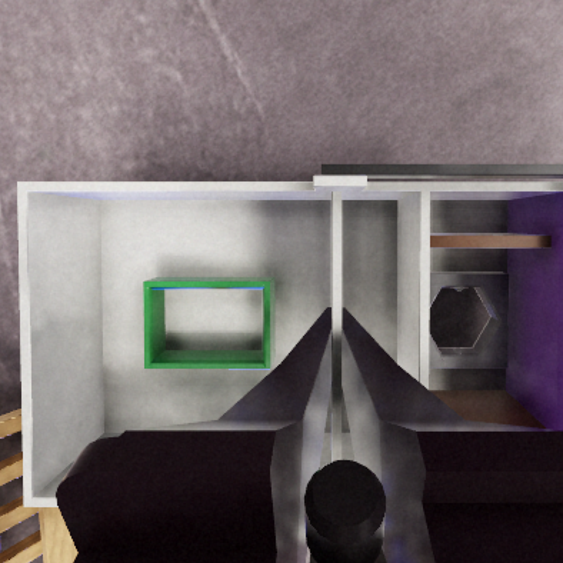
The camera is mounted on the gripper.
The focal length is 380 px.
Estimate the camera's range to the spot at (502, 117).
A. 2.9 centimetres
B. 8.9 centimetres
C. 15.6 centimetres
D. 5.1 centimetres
C
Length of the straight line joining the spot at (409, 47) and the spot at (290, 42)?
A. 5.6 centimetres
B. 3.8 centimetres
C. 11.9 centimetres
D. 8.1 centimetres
A
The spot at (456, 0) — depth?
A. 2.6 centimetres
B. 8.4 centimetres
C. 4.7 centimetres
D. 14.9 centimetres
D
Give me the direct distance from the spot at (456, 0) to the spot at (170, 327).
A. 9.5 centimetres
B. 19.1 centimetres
B
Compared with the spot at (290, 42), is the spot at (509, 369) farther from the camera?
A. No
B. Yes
A
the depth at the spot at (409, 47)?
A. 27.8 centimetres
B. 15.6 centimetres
B
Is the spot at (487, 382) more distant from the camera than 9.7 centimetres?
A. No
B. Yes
B
